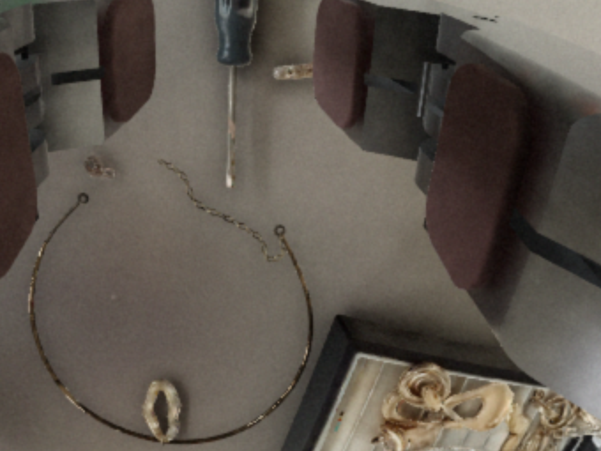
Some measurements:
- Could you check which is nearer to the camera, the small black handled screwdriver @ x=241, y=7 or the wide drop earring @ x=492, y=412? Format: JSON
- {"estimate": "small black handled screwdriver"}
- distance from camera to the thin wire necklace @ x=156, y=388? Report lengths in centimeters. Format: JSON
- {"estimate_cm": 22.2}
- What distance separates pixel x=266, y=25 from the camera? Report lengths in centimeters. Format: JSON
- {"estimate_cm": 19.9}
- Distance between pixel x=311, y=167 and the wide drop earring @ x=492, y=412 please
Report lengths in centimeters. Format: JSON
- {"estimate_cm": 14.7}
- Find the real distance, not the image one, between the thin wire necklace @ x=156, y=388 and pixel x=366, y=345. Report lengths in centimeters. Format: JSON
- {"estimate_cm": 9.7}
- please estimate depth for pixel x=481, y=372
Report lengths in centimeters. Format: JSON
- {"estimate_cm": 21.7}
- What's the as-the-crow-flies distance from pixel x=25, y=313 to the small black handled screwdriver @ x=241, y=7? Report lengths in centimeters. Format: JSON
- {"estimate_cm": 16.4}
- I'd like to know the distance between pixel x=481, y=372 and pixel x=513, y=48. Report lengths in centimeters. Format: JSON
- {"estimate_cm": 18.5}
